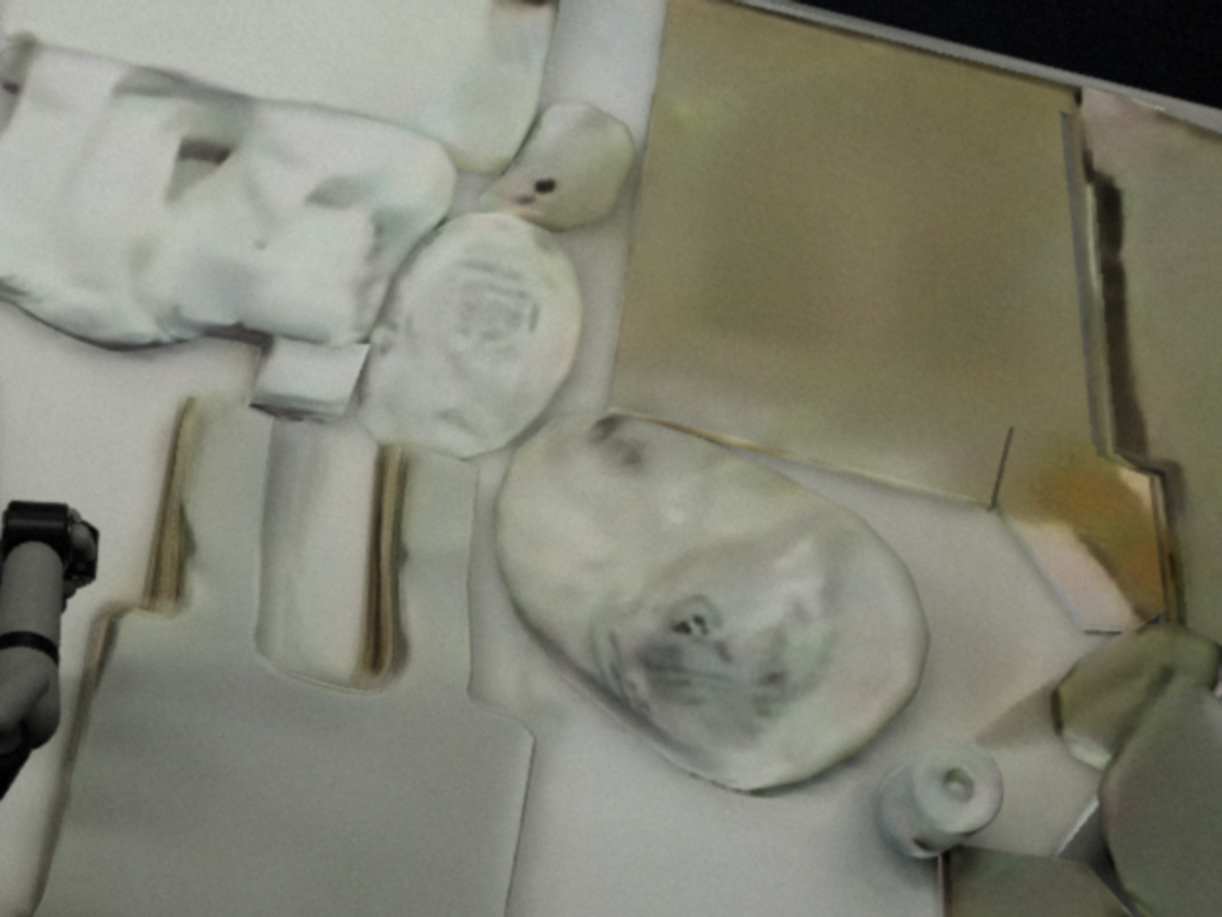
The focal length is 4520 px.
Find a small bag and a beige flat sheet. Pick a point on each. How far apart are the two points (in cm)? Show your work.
Small bag: at (571, 145), depth: about 474.4 cm
Beige flat sheet: at (835, 298), depth: about 484.7 cm
Difference in the image plane: about 32.4 cm
Depth difference = 484.7 - 474.4 = 10.3 cm
Distance = sqrt(difference in the image plane^2 + depth difference^2) = sqrt(32.4^2 + 10.3^2) = 34.0 cm
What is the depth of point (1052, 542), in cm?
484.3
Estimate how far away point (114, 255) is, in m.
4.57
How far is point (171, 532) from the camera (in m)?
4.53
